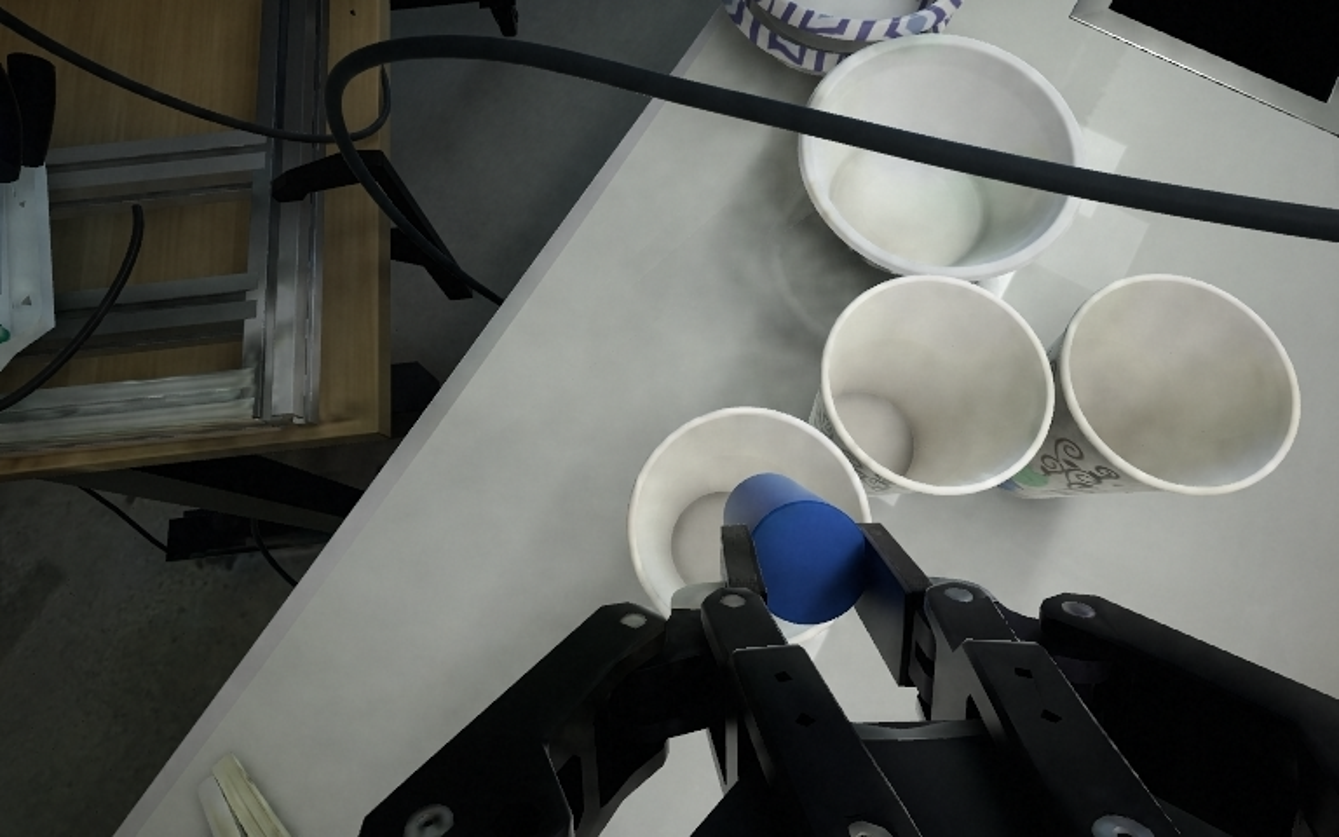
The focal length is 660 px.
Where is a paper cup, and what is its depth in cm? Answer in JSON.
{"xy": [978, 412], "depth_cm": 29.6}
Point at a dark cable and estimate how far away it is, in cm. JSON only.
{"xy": [1224, 204], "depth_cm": 19.0}
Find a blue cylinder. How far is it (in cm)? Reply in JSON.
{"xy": [790, 530], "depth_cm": 15.4}
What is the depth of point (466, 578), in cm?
34.6
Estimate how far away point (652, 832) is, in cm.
31.5
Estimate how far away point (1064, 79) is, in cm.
42.7
